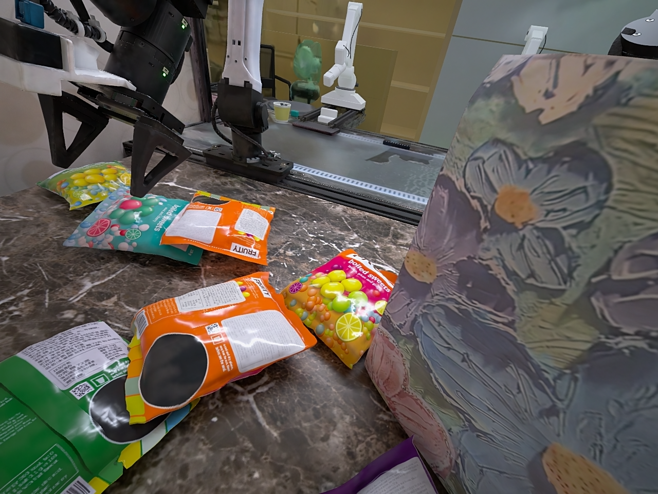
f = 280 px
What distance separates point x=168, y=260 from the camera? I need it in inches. Around 14.7 in.
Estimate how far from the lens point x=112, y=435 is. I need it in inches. Around 7.3 in.
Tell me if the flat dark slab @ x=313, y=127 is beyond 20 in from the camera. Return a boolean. True
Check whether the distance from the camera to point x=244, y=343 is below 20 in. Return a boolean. True
